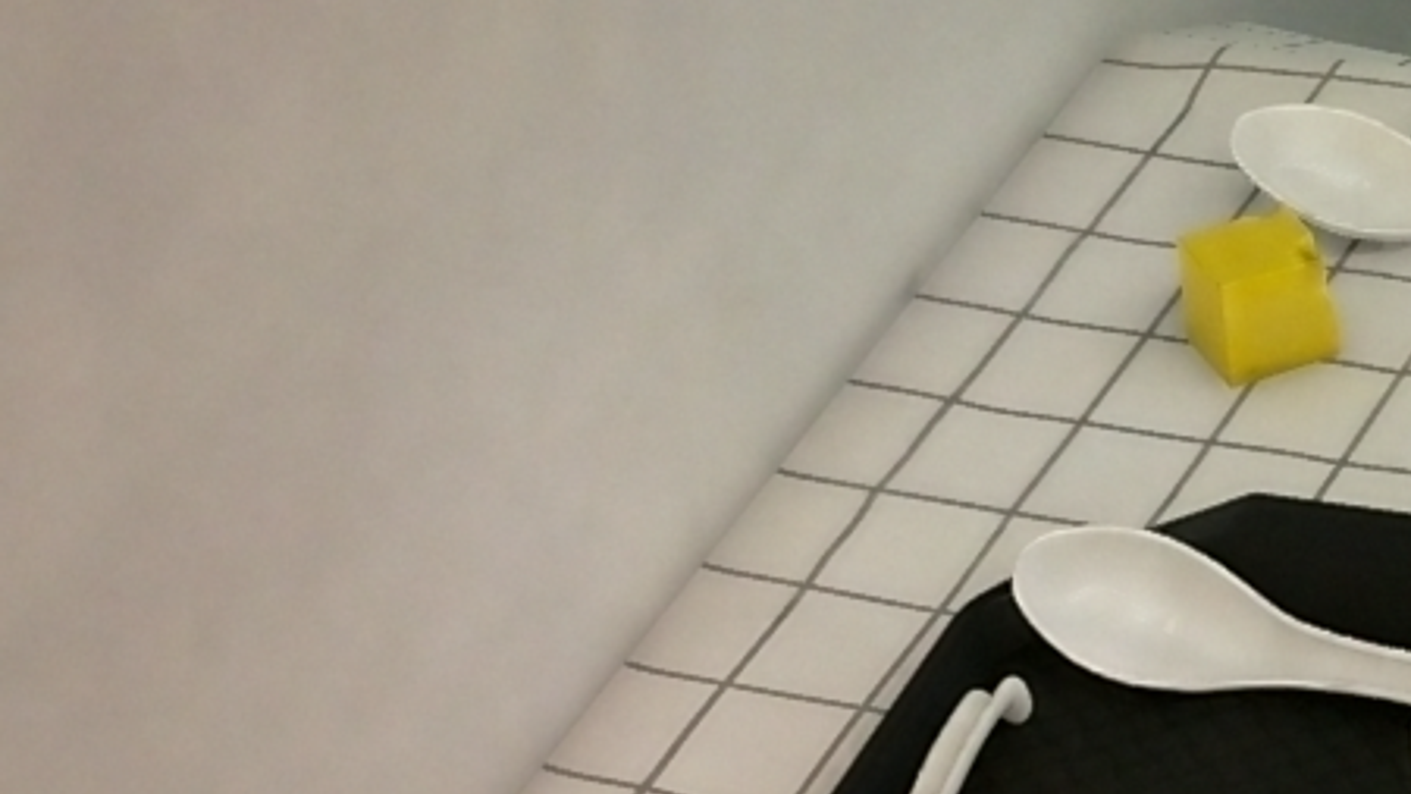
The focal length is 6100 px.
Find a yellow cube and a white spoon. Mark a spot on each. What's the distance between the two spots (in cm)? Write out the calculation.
Yellow cube: at (1227, 309), depth ≈ 172.7 cm
White spoon: at (1321, 183), depth ≈ 181.3 cm
Offset in the image plane ≈ 4.0 cm
Depth offset = 181.3 − 172.7 = 8.6 cm
Straight-line distance = √(offset in the image plane² + depth offset²) = √(4.0² + 8.6²) = 9.5 cm
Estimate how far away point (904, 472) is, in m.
1.710
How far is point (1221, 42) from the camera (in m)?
1.936
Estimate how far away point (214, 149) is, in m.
1.402
